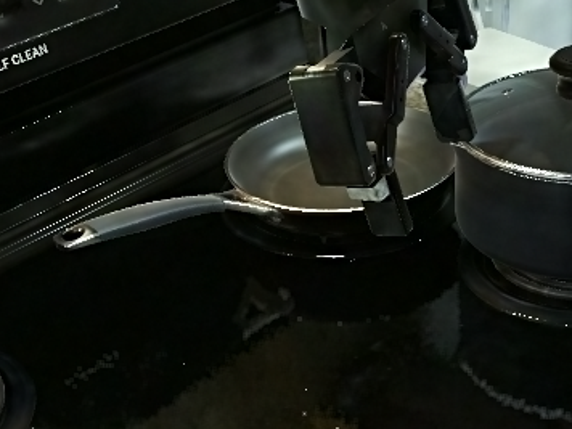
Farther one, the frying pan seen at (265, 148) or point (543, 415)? the frying pan seen at (265, 148)
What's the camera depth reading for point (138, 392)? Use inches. 31.3 inches
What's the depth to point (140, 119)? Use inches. 43.5 inches
